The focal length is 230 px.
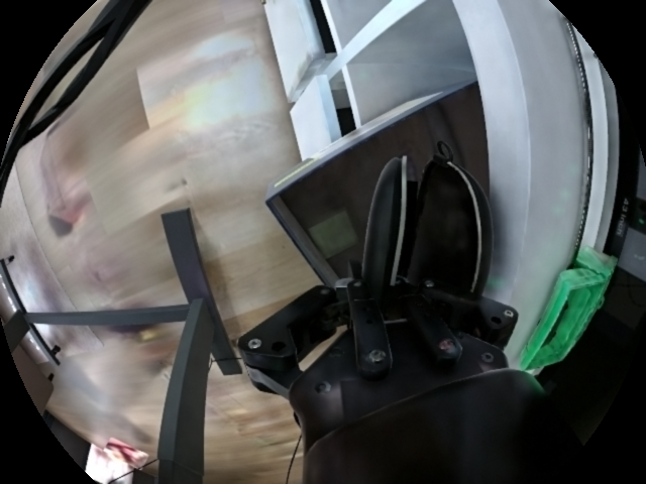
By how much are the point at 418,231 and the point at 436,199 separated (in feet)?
0.103

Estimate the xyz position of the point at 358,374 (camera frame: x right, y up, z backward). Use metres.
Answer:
(0.012, -0.044, -0.066)

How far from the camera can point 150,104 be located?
17.41 inches

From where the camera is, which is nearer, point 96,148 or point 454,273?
point 454,273

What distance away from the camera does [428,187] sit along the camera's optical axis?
15.4 centimetres

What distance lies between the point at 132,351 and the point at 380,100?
1.234 m

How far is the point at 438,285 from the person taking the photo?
11.2 centimetres

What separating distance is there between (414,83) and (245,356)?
0.348m

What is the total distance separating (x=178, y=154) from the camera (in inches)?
20.74

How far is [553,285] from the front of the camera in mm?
156

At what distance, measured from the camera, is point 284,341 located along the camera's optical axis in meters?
0.080

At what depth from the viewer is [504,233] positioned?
0.364 feet

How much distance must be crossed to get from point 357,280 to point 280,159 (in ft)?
1.879

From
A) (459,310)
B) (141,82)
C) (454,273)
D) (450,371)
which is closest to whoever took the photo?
(450,371)

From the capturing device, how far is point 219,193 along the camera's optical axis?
1.976 ft

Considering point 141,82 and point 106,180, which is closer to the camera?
point 141,82

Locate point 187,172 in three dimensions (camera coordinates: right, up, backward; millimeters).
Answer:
(-389, 198, -554)
